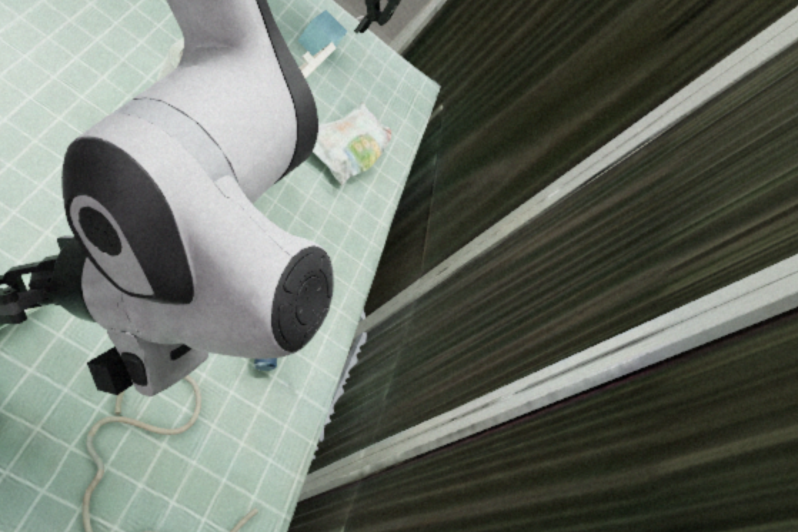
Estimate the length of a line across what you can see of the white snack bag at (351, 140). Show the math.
True span ≈ 8.9 cm
Edge pixels: (335, 121), (372, 164)
Apparent span = √((372 - 335)² + (164 - 121)²) = 57 px
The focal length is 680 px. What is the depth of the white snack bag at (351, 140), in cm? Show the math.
Distance = focal length × true span / apparent span = 680 × 8.9 / 57 = 106.2 cm
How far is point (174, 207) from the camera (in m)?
0.37
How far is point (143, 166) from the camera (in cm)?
36.4
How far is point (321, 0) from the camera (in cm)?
123.9
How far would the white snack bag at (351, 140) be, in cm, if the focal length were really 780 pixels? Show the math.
Distance = focal length × true span / apparent span = 780 × 8.9 / 57 = 121.8 cm
